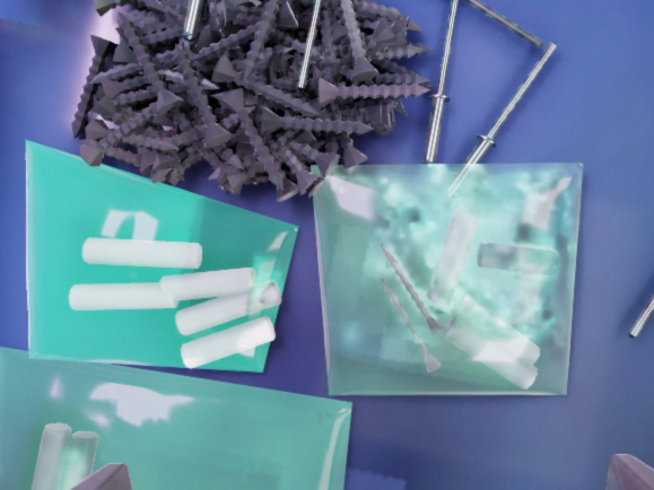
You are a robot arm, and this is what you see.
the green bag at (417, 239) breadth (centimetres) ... 6.3
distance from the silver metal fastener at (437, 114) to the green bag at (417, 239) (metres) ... 0.034
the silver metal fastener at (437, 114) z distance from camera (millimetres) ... 159
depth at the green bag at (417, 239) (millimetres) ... 149
